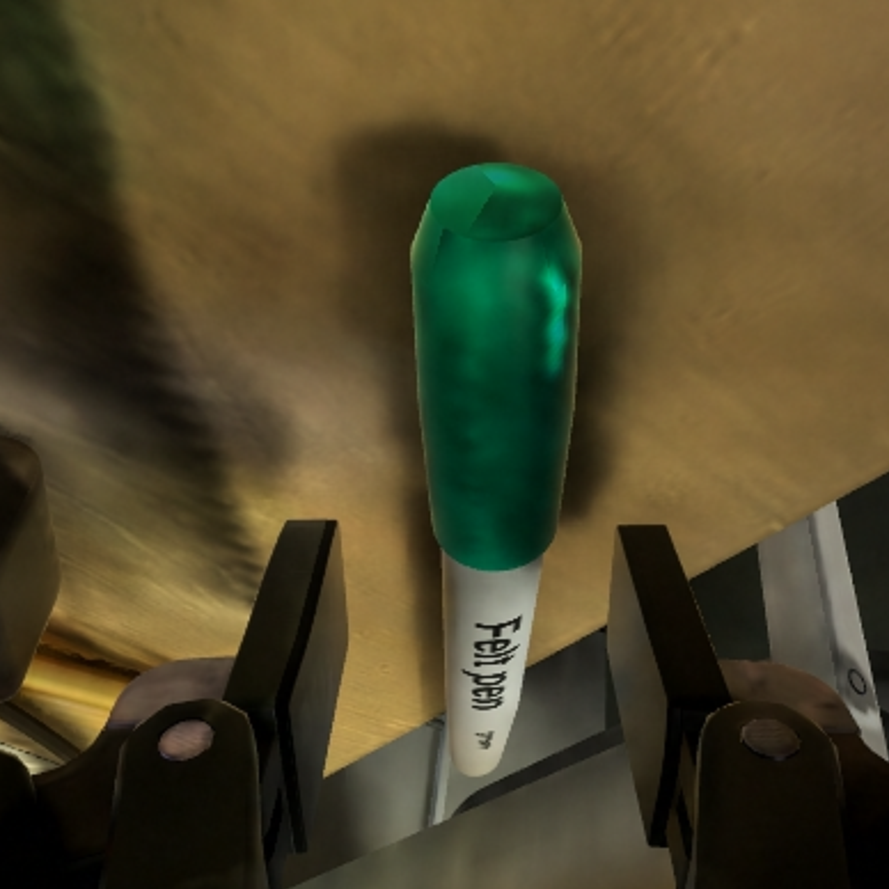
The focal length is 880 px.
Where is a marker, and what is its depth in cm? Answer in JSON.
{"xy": [489, 599], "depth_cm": 12.5}
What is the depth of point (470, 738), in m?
0.168
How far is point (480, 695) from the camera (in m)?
0.151
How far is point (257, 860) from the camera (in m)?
0.067
